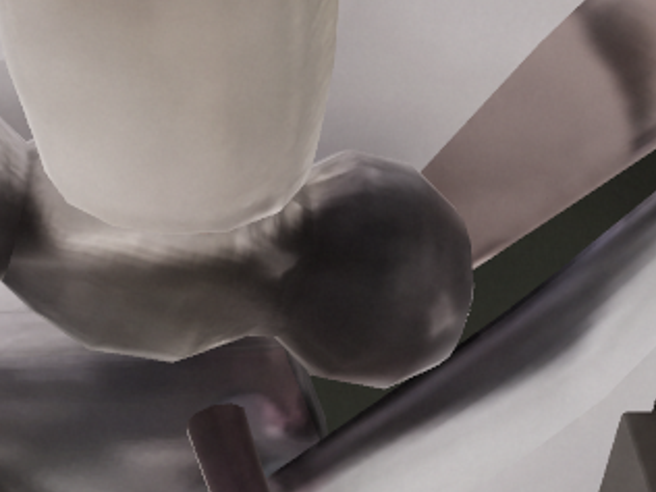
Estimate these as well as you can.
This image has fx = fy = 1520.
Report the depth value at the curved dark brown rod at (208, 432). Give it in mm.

Approximately 228 mm.

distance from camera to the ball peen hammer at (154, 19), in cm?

Close to 14.6 cm.

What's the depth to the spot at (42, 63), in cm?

Estimated at 15.6 cm.

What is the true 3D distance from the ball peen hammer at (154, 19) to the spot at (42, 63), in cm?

Best guess: 1.7 cm.

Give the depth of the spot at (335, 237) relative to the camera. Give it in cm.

Roughly 19.0 cm.

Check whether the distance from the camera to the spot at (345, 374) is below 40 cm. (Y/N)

Y

